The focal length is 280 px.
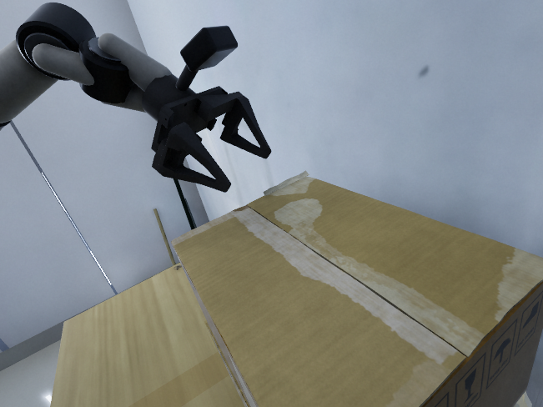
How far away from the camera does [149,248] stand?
1851mm

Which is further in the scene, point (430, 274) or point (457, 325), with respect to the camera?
point (430, 274)

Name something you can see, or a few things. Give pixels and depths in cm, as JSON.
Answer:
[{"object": "brown cardboard box", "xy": [327, 293], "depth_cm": 24.3}]

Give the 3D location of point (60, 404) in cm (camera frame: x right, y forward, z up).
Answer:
(-42.0, 56.0, -39.9)

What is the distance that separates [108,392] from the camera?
563mm

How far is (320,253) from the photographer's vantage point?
0.955 ft

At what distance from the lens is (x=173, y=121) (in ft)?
1.002

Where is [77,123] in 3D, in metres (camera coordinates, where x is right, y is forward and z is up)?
(-1.029, 1.444, 0.427)

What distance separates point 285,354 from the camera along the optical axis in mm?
203

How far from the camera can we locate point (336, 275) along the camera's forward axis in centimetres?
25.8

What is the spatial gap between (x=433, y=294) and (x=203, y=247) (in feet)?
0.790

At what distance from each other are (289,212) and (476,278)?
0.207m

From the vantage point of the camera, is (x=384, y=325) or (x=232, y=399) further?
(x=232, y=399)

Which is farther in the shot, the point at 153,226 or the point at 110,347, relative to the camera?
the point at 153,226

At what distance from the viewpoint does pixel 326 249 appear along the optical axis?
11.56 inches

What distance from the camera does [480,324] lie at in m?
0.195

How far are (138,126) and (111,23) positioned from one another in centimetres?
52.0

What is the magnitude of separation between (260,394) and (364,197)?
25.8 cm
